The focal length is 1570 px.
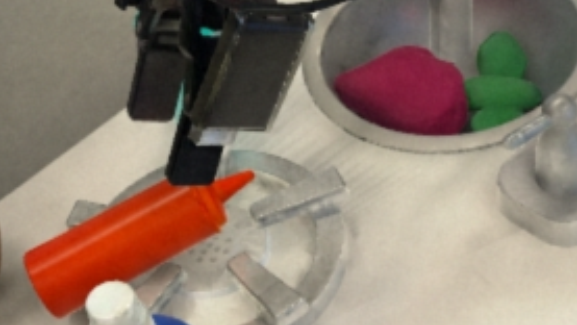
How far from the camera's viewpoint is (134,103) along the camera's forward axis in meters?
0.727

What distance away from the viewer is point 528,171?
29.73 inches

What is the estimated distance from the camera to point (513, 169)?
2.486ft

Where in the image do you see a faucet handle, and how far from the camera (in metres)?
(561, 132), 0.720 metres

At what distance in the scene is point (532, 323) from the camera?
2.333ft

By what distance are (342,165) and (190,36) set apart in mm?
173

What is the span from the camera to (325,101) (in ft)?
2.735

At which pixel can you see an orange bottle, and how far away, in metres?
(67, 271), 0.727 metres

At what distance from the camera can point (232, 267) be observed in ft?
2.411

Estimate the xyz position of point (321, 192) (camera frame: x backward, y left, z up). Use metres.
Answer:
(-0.756, -0.016, -0.015)

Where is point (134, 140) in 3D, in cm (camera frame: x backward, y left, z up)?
(-84.3, 8.2, 1.2)

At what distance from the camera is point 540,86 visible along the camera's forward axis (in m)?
0.886

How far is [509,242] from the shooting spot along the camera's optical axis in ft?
2.451
